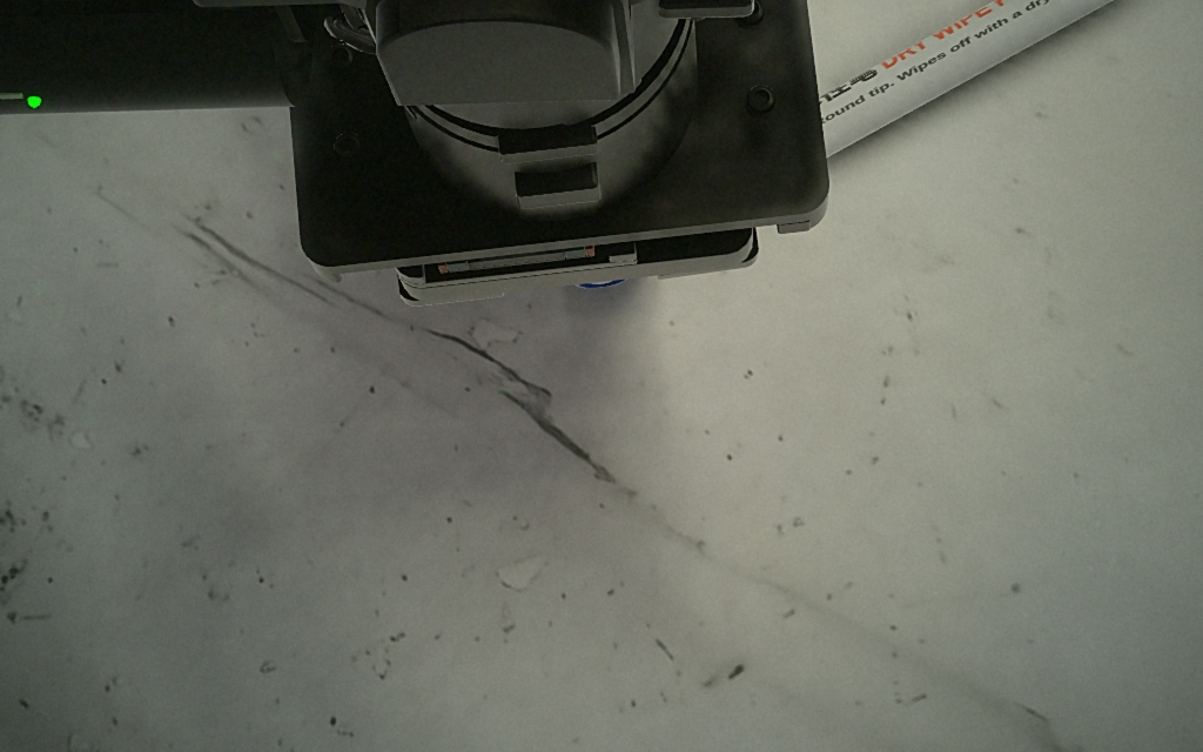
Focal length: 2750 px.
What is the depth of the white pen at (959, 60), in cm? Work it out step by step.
True size ≈ 1.3 cm
Edge pixels: (942, 29), (969, 78)
Size in pixels = √((969 − 942)² + (78 − 29)²) = 56 px
Depth = focal length × true size ÷ size in pixels = 2750 × 1.3 ÷ 56 = 63.8 cm
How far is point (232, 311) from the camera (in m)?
0.638
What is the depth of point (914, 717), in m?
0.609
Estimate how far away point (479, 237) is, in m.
0.527
